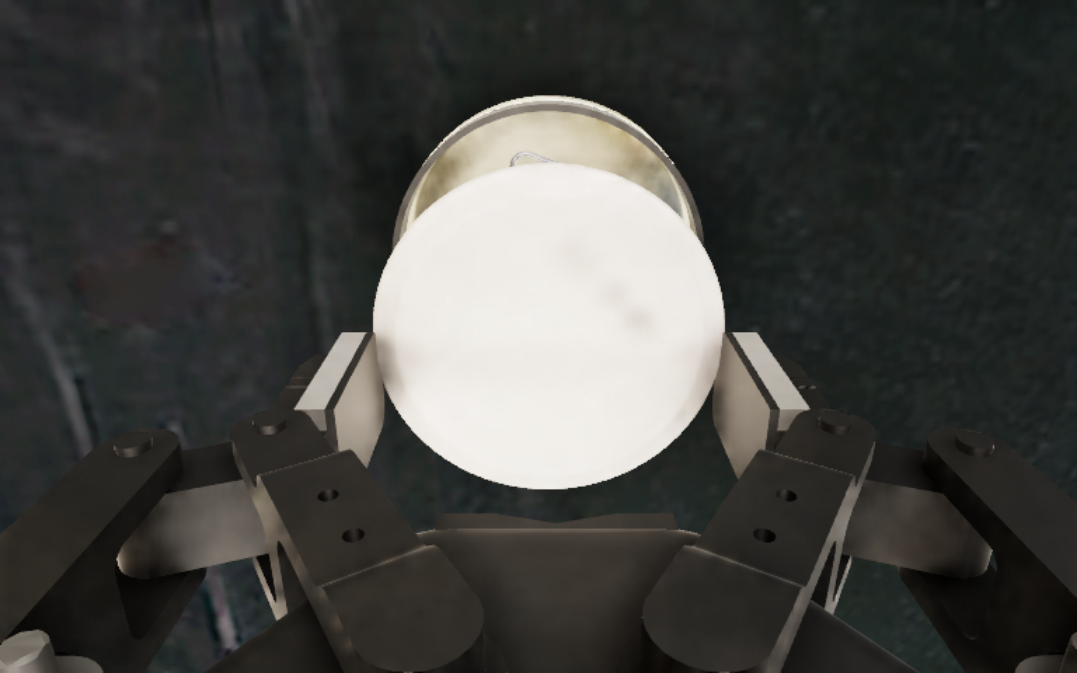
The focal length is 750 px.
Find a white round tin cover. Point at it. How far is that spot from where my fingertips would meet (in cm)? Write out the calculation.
Where the fingertips would meet: at (548, 371), depth ≈ 16.2 cm
White round tin cover: at (544, 324), depth ≈ 15.2 cm
Ahead = object depth − fingertip depth = 15.2 − 16.2 = -1.0 cm
Right of the fingertips ≈ -0.1 cm
Down from the fingertips ≈ -1.0 cm
Total distance = √(ahead² + right² + down²) = √((-1.0)² + (-0.1)² + (-1.0)²) = 1.4 cm
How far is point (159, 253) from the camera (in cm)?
19.6
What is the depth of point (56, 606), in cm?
8.3
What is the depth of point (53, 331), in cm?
20.5
